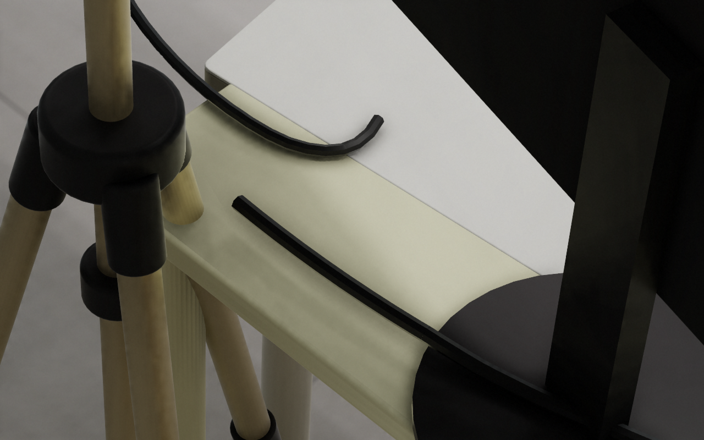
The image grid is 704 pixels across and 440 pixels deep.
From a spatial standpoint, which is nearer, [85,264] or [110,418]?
[85,264]

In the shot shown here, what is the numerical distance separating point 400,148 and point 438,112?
0.131ft

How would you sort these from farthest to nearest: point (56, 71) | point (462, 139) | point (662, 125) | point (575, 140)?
point (56, 71), point (462, 139), point (575, 140), point (662, 125)

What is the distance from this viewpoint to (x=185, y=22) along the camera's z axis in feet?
8.541

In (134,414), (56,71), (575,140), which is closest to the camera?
(575,140)

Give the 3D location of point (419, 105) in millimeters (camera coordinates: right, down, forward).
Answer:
(42, -71, 1536)

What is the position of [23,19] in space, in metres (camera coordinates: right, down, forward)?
(-0.345, -0.210, 2.595)

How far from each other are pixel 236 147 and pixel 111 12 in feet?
0.839

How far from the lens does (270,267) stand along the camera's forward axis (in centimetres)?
144.5

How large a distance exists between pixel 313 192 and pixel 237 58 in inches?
4.77

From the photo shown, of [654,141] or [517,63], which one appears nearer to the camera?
[654,141]

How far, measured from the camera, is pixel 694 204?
120.1 cm

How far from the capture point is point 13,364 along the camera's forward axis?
2.293 meters

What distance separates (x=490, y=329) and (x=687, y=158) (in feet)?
0.822

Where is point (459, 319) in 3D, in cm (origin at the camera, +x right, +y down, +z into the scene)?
(6.1, 5.7, 141.3)

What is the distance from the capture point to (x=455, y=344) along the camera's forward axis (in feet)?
4.540

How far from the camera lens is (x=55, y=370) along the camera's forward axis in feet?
7.515

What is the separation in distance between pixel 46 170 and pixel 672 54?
14.71 inches

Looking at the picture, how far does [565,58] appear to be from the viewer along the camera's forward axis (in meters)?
1.255

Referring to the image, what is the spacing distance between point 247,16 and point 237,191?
1.148m

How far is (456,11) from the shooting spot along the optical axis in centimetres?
134.0

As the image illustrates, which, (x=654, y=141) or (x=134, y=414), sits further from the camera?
(x=134, y=414)

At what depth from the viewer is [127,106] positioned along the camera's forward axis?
52.03 inches
